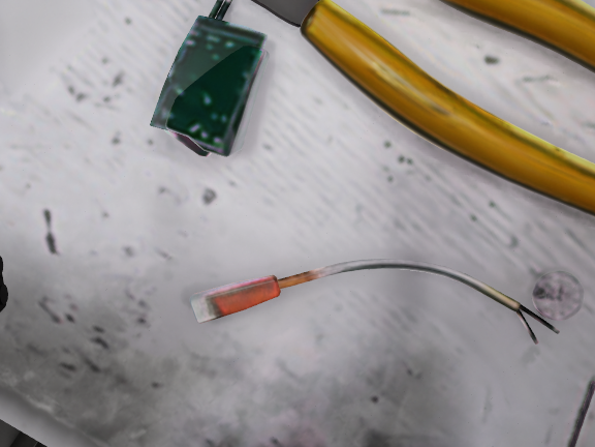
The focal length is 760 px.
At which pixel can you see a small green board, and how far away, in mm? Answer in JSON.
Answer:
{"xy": [188, 108], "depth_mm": 189}

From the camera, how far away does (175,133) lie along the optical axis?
7.98 inches

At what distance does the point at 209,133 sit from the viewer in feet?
0.609

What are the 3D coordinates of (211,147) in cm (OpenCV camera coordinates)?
(-2.1, -1.8, 18.5)

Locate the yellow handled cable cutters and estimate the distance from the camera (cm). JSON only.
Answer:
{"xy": [458, 114], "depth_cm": 19.4}

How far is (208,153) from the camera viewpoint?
8.04 inches

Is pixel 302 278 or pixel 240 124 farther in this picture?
pixel 302 278

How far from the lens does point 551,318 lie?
0.211m

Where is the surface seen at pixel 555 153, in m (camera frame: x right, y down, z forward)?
(0.067, -0.018, 0.197)

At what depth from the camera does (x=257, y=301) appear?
21.2 cm

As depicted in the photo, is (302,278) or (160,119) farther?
(302,278)

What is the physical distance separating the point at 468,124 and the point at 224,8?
0.070 metres

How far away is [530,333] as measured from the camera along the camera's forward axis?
21.3 cm

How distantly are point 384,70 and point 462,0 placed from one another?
26mm

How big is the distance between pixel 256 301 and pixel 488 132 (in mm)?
77

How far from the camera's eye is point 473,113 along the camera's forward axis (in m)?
0.195

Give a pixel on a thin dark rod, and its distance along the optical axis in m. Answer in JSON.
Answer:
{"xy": [574, 438], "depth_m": 0.217}

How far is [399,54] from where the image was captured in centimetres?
19.5

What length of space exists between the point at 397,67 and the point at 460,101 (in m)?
0.019
